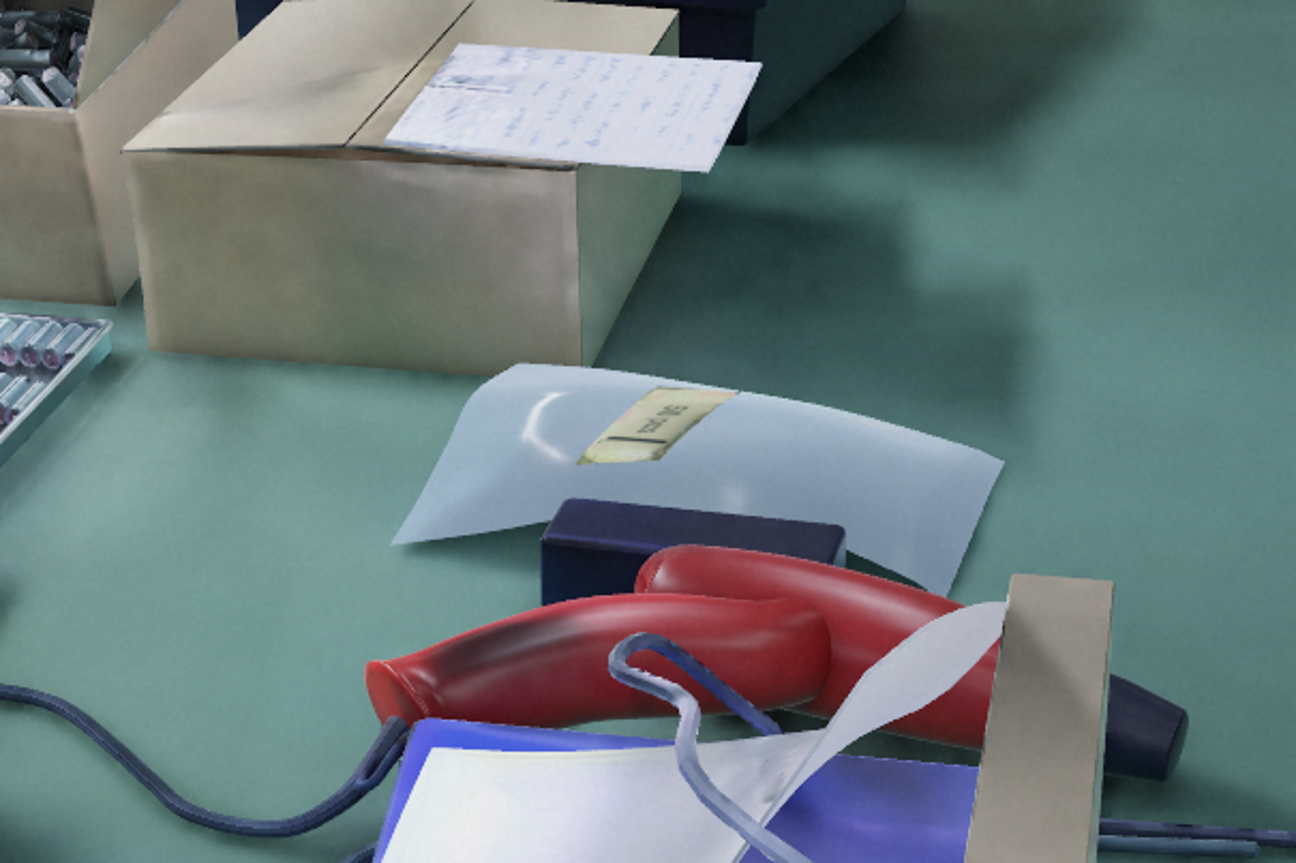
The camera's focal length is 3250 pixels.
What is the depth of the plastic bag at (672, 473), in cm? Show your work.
Physical span ≈ 28.8 cm
Edge pixels: (443, 452), (984, 502)
Span in the image = √((984 − 443)² + (502 − 452)²) = 543 px
Depth = focal length × physical span ÷ span in the image = 3250 × 28.8 ÷ 543 = 172.4 cm
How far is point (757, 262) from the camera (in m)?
2.051
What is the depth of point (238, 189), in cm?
187.6
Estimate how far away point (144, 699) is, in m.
1.538
